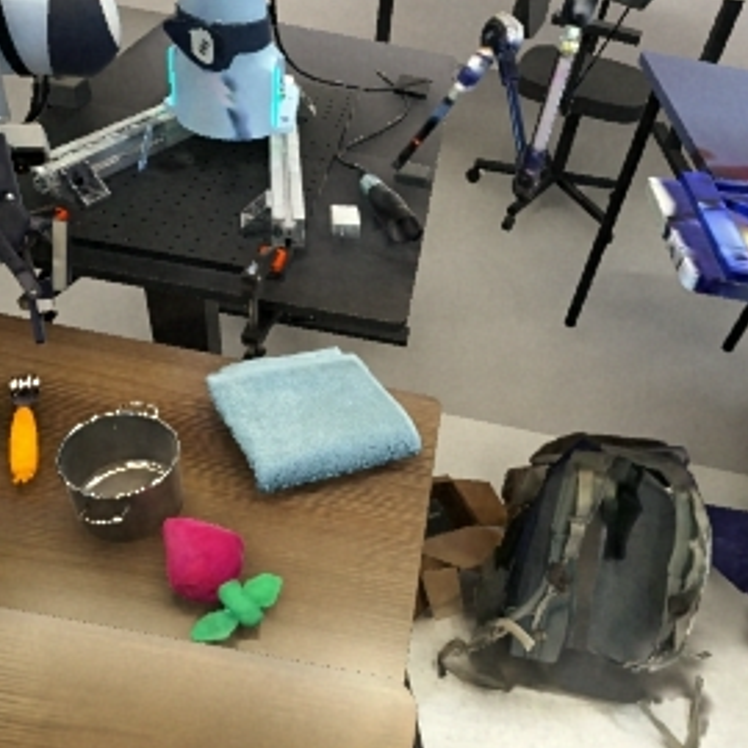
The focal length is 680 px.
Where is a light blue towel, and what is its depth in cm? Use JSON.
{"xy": [333, 403], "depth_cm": 69.9}
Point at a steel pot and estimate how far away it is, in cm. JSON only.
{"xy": [112, 505], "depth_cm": 54.4}
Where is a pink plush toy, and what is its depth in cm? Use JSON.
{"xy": [198, 547], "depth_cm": 54.2}
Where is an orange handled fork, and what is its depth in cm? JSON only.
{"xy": [26, 464], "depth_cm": 59.9}
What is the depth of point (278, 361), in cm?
72.1
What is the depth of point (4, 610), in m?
0.39
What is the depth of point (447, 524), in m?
1.34
